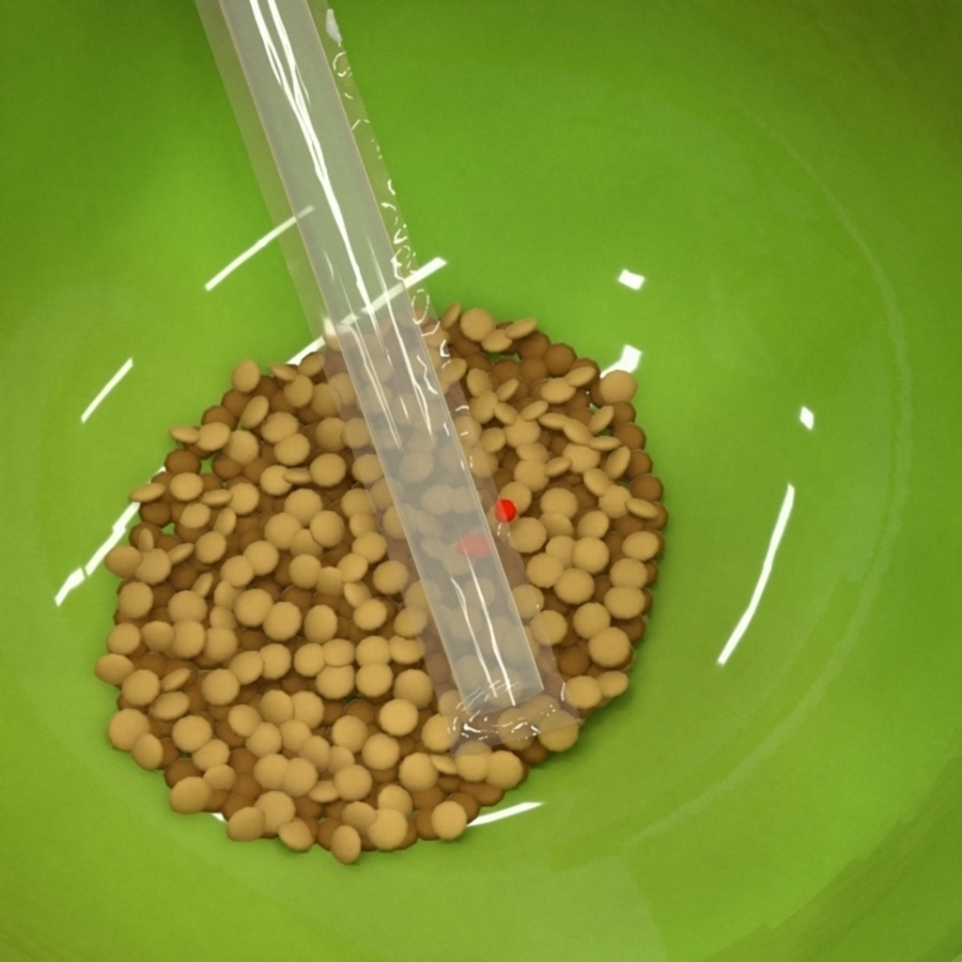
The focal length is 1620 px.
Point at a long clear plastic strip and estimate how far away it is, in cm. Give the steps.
Position in the image: (324, 203)
Endpoints: (328, 381), (445, 341)
Apparent span = √((445 − 328)² + (381 − 341)²) = 124 px
Real span ≈ 1.8 cm
Distance from the camera = focal length × real span ÷ apparent span = 1620 × 1.8 ÷ 124 = 23.5 cm
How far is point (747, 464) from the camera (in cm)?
25.7
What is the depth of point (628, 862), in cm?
22.7
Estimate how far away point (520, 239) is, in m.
0.274
